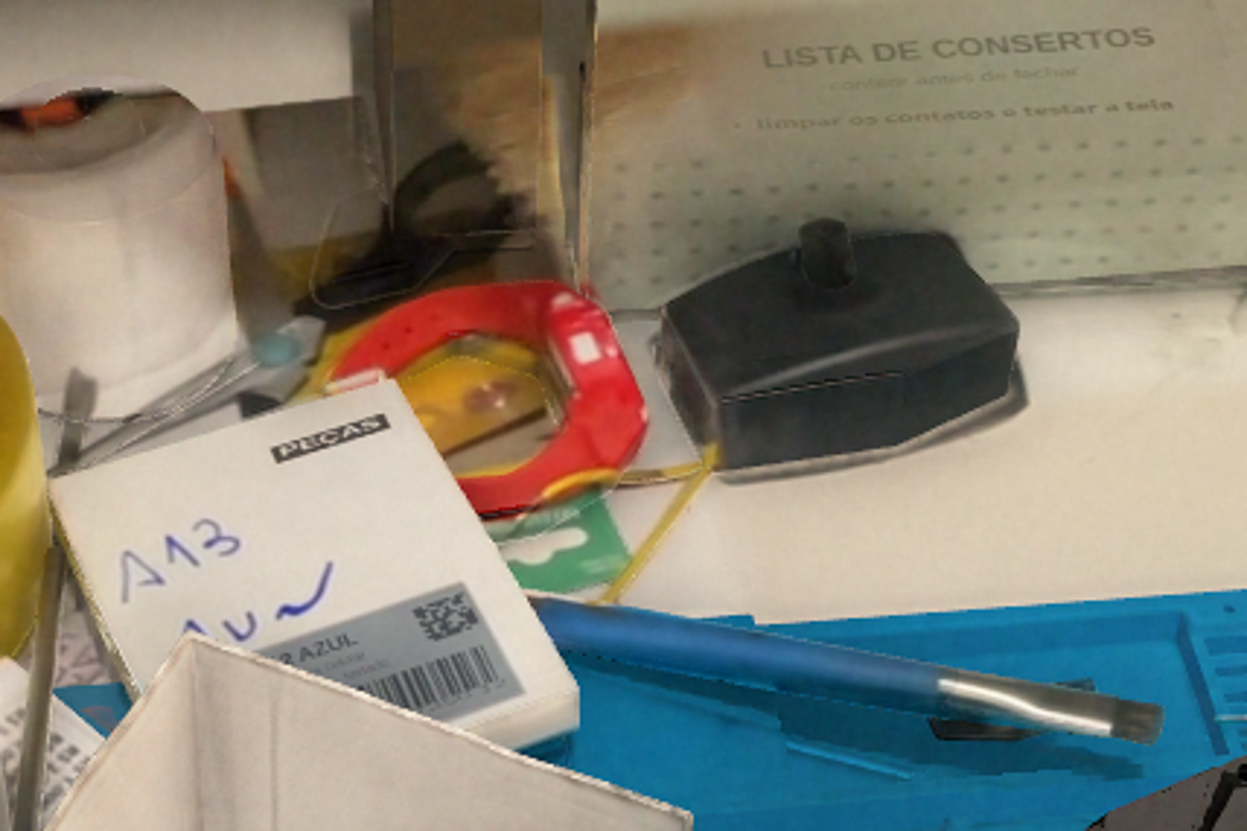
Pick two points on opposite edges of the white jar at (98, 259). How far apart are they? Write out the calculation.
Real size ≈ 7.7 cm
Opposite edges: (82, 76), (113, 419)
Size in pixels = sqrt((113 - 82)^2 + (419 - 76)^2) = 344 px
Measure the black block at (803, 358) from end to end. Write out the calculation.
Real size ≈ 7.5 cm
Opposite edges: (682, 420), (975, 273)
Size in pixels = sqrt((975 - 682)^2 + (420 - 273)^2) = 328 px
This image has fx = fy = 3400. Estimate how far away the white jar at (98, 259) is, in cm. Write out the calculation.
Depth = focal length * real size / size in pixels = 3400 * 7.7 / 344 = 76.1 cm
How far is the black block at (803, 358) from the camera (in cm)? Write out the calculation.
Depth = focal length * real size / size in pixels = 3400 * 7.5 / 328 = 77.7 cm
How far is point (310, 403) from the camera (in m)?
0.73
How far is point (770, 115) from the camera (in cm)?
76.2
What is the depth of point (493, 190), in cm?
78.5
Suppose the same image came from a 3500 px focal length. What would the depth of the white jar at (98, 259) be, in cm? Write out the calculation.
Depth = focal length * real size / size in pixels = 3500 * 7.7 / 344 = 78.3 cm
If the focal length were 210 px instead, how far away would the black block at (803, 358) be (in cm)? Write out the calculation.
Depth = focal length * real size / size in pixels = 210 * 7.5 / 328 = 4.8 cm
